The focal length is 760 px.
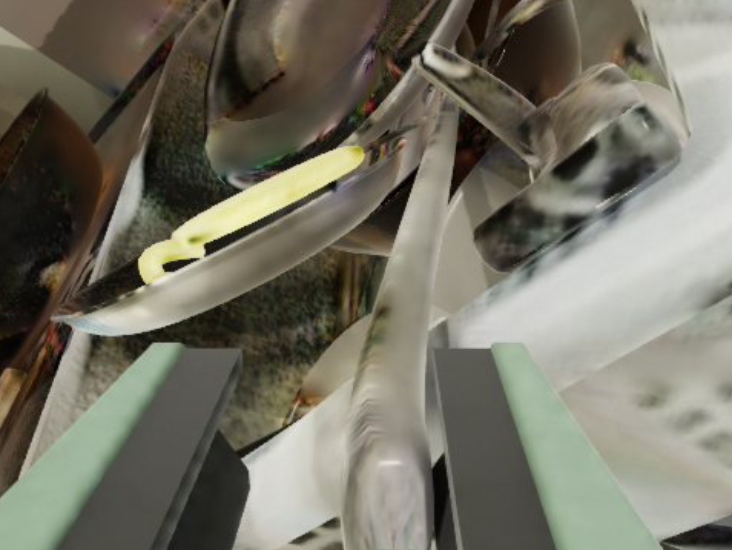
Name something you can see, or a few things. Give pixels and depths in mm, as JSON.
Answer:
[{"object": "yellow handled utensil", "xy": [257, 205], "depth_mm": 316}, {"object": "metal utensil", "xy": [482, 91], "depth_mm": 283}]

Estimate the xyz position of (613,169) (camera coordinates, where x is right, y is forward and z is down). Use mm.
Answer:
(43, 130, -18)

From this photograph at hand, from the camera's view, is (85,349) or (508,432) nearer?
(508,432)

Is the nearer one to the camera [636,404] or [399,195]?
[636,404]

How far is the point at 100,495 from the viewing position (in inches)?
2.72

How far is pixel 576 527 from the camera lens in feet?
0.20

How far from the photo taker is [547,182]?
0.454ft

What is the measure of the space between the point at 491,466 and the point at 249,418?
37.7 centimetres

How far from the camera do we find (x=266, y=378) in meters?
0.46

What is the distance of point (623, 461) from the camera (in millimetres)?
229

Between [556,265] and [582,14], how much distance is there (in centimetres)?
39.3

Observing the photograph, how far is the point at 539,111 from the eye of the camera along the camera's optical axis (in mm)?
282

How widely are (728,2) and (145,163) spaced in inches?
16.19

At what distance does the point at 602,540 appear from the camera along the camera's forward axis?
6.0cm

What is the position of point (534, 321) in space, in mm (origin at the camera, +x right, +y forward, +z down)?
(31, 140, 9)

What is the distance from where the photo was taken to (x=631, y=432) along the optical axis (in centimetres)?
21.5

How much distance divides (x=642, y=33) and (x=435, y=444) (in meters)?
0.35

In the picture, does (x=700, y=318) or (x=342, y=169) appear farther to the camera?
(x=342, y=169)
